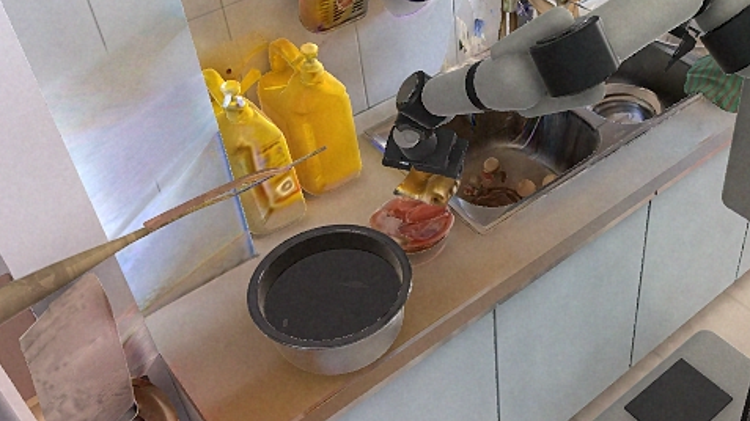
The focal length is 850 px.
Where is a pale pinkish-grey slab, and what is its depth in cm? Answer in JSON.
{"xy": [71, 347], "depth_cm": 110.7}
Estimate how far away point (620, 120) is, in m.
1.98
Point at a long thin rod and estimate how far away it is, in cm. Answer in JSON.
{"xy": [18, 289], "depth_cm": 110.2}
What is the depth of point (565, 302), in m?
1.70
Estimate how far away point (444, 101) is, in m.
1.07
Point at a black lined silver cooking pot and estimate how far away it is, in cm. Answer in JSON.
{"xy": [359, 275], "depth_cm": 137.7}
